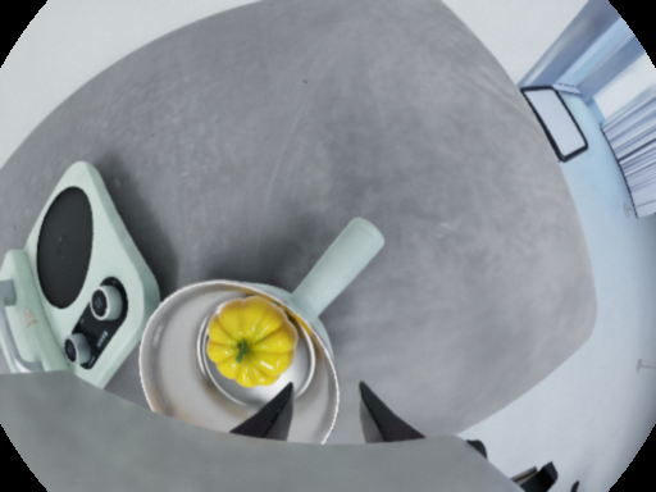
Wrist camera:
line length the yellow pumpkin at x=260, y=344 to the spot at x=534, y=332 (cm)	33.4
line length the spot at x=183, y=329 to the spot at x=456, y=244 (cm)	29.7
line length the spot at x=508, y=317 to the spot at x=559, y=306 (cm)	11.0
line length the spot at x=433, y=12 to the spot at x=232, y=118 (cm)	46.4
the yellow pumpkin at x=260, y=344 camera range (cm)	18.6
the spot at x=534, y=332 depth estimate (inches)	9.8
